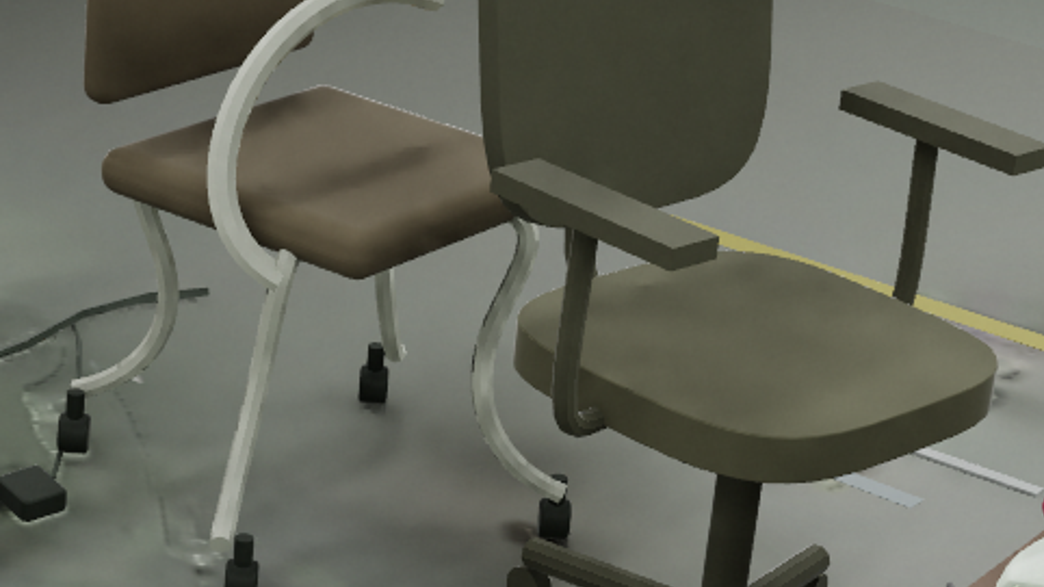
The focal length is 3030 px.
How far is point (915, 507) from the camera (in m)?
4.208
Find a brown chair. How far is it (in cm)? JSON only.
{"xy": [345, 152], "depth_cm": 381.1}
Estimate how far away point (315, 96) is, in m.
3.998
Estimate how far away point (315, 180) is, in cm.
370.4
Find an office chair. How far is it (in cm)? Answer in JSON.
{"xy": [744, 343], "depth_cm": 339.5}
